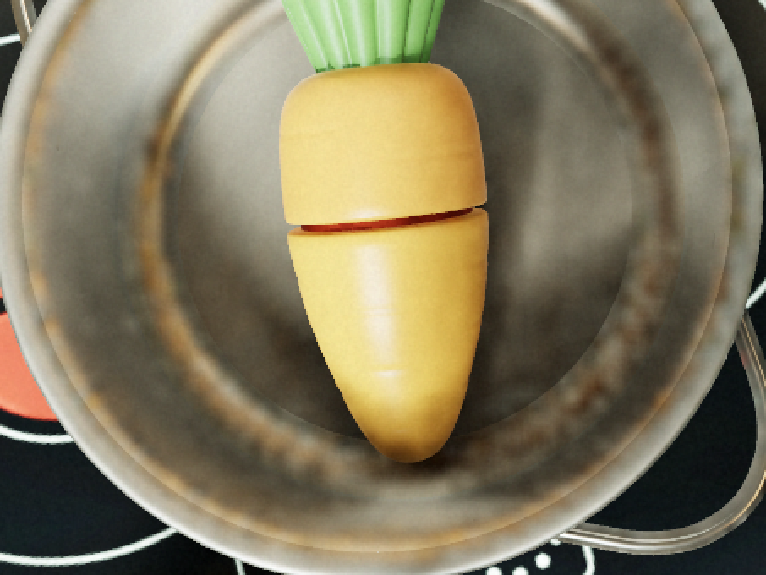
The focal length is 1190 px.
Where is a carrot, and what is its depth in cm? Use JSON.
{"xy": [406, 320], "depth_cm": 20.2}
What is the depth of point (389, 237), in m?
0.199
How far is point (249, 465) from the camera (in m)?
0.220
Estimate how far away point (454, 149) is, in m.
0.204
